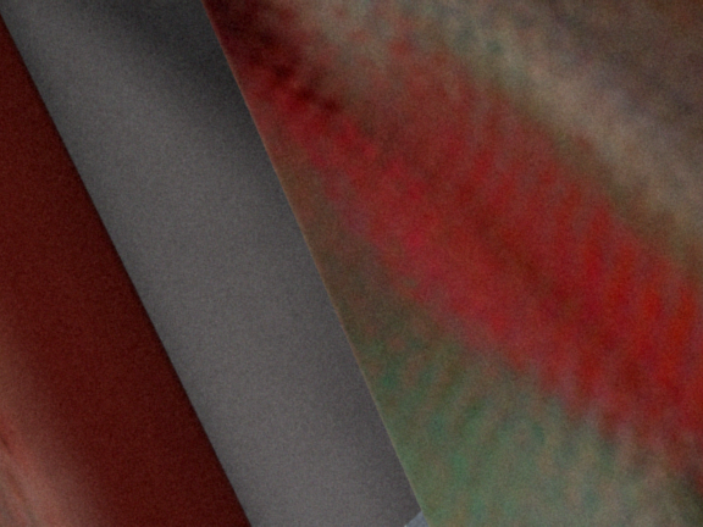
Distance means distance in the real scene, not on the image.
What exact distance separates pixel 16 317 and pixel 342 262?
0.07 m

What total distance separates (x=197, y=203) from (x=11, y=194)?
0.06 m

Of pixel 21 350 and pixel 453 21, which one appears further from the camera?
pixel 21 350

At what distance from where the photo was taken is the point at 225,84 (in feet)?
2.06

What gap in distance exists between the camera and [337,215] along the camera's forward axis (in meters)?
0.53

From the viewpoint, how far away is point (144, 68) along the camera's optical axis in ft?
2.01

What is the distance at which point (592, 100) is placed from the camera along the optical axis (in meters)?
0.47

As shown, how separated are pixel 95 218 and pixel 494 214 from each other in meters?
0.11

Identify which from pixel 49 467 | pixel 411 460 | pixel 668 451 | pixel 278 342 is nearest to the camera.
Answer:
pixel 668 451

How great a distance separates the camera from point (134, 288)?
0.60m

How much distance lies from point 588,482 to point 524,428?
14 millimetres

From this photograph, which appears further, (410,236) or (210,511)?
(210,511)

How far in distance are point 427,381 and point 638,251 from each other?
2.53 inches

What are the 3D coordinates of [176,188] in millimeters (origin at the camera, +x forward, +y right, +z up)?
(620, -33, 14)

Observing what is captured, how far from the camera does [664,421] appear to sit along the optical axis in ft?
1.63

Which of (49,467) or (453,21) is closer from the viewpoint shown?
(453,21)

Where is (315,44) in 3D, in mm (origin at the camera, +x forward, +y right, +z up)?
(505, -5, 33)

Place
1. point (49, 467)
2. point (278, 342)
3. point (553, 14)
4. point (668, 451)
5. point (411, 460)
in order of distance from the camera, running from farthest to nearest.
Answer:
1. point (278, 342)
2. point (49, 467)
3. point (411, 460)
4. point (668, 451)
5. point (553, 14)

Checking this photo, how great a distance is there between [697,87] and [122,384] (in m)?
0.17

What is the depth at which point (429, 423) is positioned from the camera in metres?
0.54

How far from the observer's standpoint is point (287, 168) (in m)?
0.53

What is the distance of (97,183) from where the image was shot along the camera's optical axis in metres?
0.61

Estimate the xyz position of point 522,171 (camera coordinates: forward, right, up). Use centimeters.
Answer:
(48.7, 2.5, 1.4)
